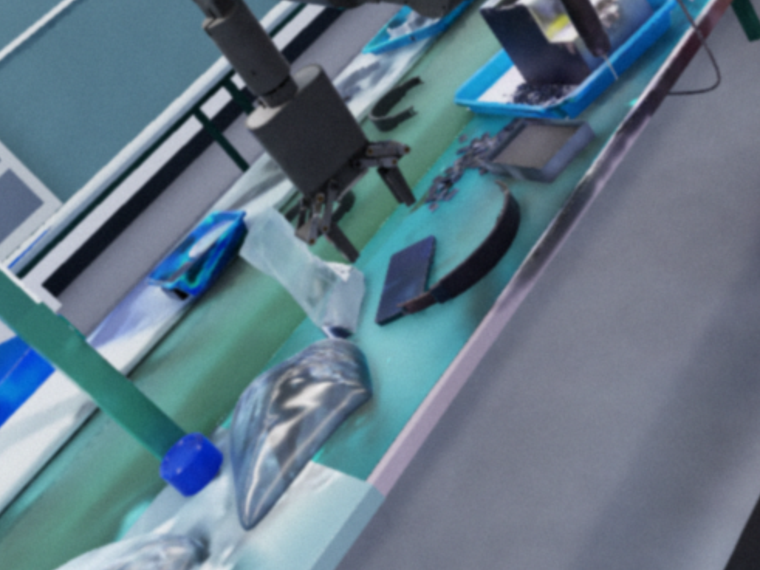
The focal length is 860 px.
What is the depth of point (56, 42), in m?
1.303
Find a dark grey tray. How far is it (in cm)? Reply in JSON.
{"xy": [534, 137], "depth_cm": 124.3}
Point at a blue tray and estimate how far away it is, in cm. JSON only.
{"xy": [502, 82], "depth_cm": 151.1}
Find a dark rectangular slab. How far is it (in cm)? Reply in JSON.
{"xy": [407, 282], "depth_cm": 116.0}
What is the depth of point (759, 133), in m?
2.366
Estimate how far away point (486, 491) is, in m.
1.976
